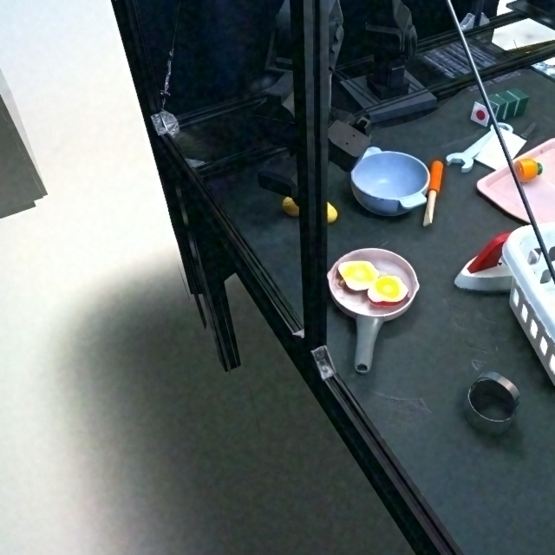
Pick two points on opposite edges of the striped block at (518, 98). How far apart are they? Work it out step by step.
Real size ≈ 5.1 cm
Edges: (516, 87), (523, 114)
Size in the image = sqrt((523 - 516)^2 + (114 - 87)^2) = 28 px
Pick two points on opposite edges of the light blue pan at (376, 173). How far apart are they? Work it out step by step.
Real size ≈ 11.7 cm
Edges: (350, 175), (426, 191)
Size in the image = sqrt((426 - 350)^2 + (191 - 175)^2) = 78 px
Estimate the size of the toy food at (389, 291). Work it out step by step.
Real size ≈ 5.4 cm
Edges: (367, 291), (408, 291)
Size in the image = 408 - 367 = 41 px
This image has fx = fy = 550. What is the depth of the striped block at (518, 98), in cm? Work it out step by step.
Distance from the camera = focal length * real size / size in the image = 550 * 5.1 / 28 = 100.2 cm
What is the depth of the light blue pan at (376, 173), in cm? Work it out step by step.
Distance from the camera = focal length * real size / size in the image = 550 * 11.7 / 78 = 82.5 cm
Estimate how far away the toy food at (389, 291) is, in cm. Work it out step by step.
Distance from the camera = focal length * real size / size in the image = 550 * 5.4 / 41 = 72.4 cm
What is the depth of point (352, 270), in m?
0.76
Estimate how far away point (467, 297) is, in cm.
74.4
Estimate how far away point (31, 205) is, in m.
2.14
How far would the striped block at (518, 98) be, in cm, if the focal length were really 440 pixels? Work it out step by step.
Distance from the camera = focal length * real size / size in the image = 440 * 5.1 / 28 = 80.1 cm
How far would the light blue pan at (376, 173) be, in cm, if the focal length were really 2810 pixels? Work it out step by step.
Distance from the camera = focal length * real size / size in the image = 2810 * 11.7 / 78 = 421.5 cm
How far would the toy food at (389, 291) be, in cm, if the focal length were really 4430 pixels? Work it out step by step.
Distance from the camera = focal length * real size / size in the image = 4430 * 5.4 / 41 = 583.5 cm
